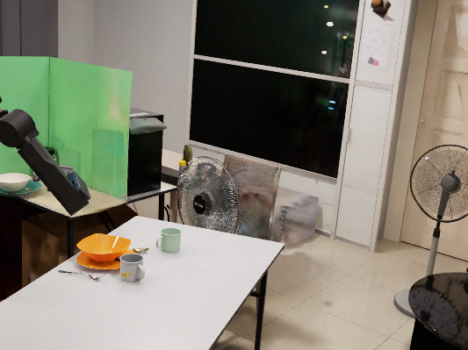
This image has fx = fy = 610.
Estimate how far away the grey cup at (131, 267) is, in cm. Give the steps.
True size ≈ 8.9 cm
Edge pixels: (120, 268), (143, 267)
Size in the image = √((143 - 120)² + (268 - 267)²) = 23 px
Depth = focal length · true size / size in the image = 610 · 8.9 / 23 = 236.0 cm
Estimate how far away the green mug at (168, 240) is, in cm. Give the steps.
True size ≈ 10.3 cm
Edge pixels: (156, 239), (180, 241)
Size in the image = √((180 - 156)² + (241 - 239)²) = 24 px
Depth = focal length · true size / size in the image = 610 · 10.3 / 24 = 261.8 cm
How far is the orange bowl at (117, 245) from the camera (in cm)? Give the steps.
True size ≈ 19.5 cm
Edge pixels: (77, 243), (124, 251)
Size in the image = √((124 - 77)² + (251 - 243)²) = 48 px
Depth = focal length · true size / size in the image = 610 · 19.5 / 48 = 247.8 cm
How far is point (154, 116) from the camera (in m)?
3.226
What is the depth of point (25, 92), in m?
3.289
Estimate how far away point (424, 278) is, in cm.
326.1
